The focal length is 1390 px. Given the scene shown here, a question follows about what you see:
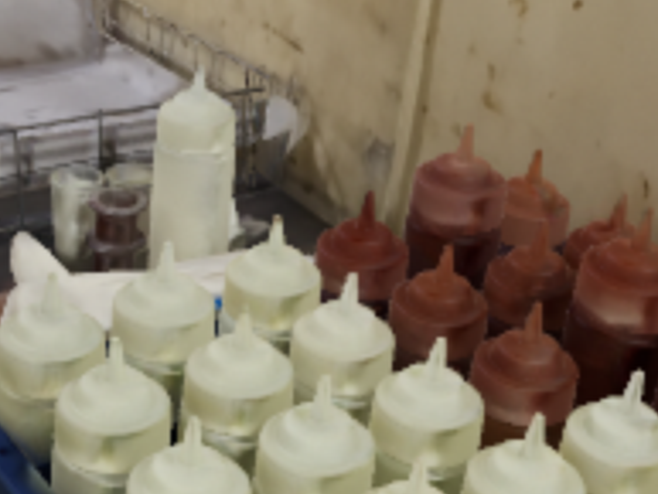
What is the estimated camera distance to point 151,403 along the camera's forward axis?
655mm

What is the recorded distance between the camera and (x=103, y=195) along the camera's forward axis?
1.055m

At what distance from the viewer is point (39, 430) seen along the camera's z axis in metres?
0.698

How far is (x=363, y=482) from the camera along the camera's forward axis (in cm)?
64.3

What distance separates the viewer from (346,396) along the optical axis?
72.8 cm

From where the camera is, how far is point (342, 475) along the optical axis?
2.072 ft

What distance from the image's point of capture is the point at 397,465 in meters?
0.684

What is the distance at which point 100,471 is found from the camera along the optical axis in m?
0.645
